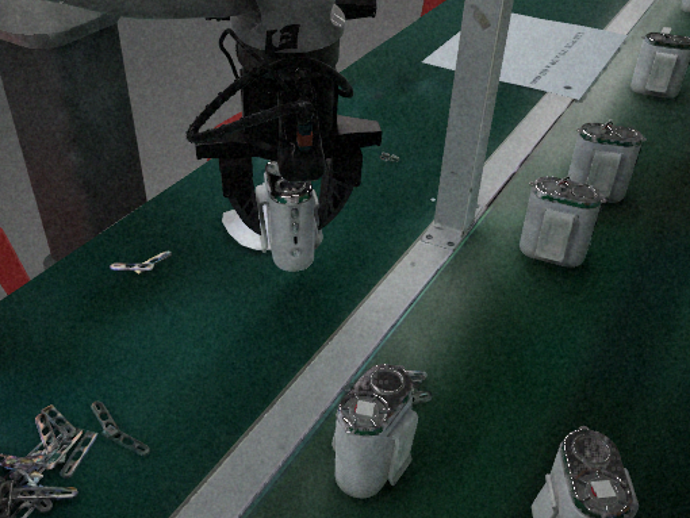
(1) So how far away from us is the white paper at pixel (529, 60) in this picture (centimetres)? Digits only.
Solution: 119.7
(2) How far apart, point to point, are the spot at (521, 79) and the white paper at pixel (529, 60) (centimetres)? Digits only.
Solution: 8.0
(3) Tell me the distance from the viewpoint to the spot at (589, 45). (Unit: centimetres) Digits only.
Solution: 124.7
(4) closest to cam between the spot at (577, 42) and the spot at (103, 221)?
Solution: spot at (103, 221)
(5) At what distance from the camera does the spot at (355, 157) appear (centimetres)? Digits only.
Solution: 59.5
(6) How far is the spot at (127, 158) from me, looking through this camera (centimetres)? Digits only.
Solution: 86.6
